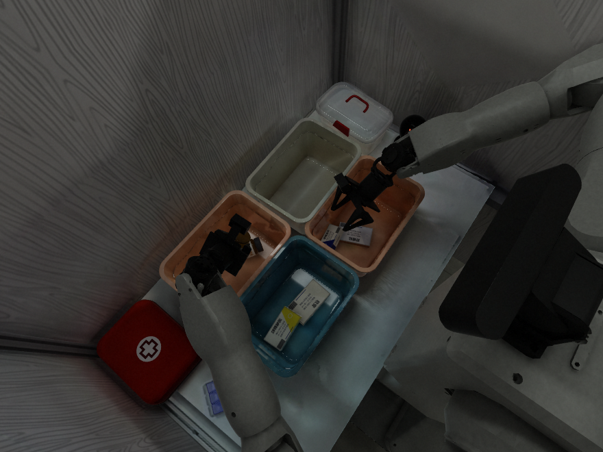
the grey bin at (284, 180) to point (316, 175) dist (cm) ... 11.4
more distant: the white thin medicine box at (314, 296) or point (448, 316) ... white thin medicine box at (314, 296)
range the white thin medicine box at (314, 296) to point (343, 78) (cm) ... 82.1
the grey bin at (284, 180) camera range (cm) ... 122.2
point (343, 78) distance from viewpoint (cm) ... 132.9
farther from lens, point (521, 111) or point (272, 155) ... point (272, 155)
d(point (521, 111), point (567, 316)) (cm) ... 59.4
